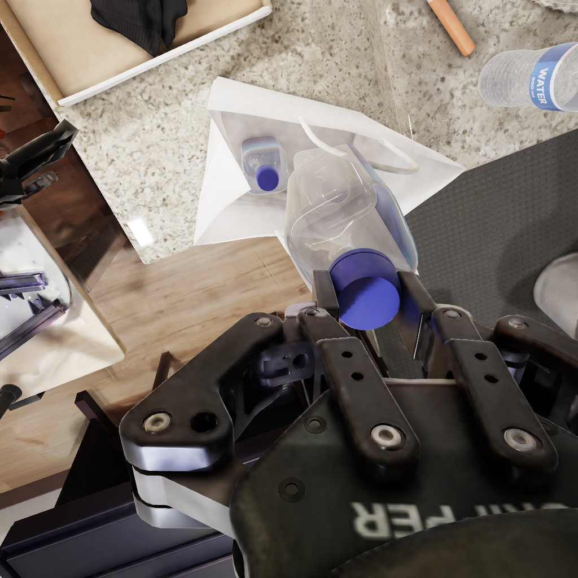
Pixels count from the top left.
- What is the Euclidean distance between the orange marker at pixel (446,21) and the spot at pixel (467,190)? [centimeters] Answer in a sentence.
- The direct distance between the orange marker at pixel (446,21) and the spot at pixel (467,190) works out to 128.8 centimetres.
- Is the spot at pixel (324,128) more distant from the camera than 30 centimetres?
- Yes
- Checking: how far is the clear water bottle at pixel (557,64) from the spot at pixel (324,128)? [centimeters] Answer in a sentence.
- As the crow flies, the clear water bottle at pixel (557,64) to the spot at pixel (324,128) is 32.3 centimetres.
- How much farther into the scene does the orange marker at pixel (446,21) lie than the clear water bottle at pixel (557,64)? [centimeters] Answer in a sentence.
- Relative to the camera, the orange marker at pixel (446,21) is deeper than the clear water bottle at pixel (557,64) by 8.2 centimetres.
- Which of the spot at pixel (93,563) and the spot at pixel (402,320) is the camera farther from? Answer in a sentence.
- Of the two, the spot at pixel (93,563) and the spot at pixel (402,320), the farther is the spot at pixel (93,563).
